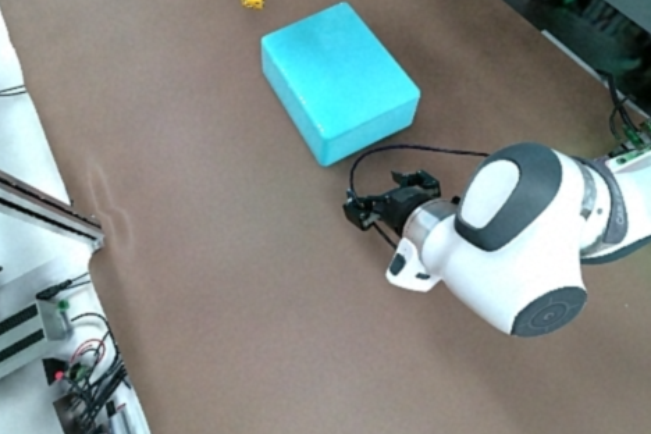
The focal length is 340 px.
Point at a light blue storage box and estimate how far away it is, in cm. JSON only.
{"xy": [320, 88], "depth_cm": 69.7}
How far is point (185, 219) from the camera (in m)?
0.721
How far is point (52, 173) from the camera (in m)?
0.796
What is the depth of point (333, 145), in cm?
68.1
